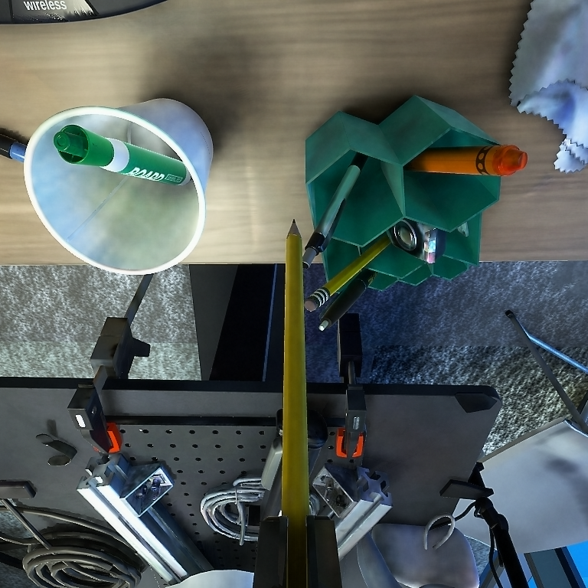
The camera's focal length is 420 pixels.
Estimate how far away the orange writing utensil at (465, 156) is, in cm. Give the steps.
Actual size ≈ 1.4 cm
Endpoints: (465, 146), (465, 173)
Size in pixels = 173 − 146 = 27 px
Distance = focal length × actual size ÷ size in pixels = 420 × 1.4 ÷ 27 = 21.8 cm
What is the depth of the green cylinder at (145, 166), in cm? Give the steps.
Actual size ≈ 1.7 cm
Endpoints: (143, 178), (150, 150)
Size in pixels = √((150 − 143)² + (178 − 150)²) = 29 px
Distance = focal length × actual size ÷ size in pixels = 420 × 1.7 ÷ 29 = 24.6 cm
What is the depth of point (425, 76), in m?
0.275
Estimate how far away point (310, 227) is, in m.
0.338
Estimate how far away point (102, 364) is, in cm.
43.7
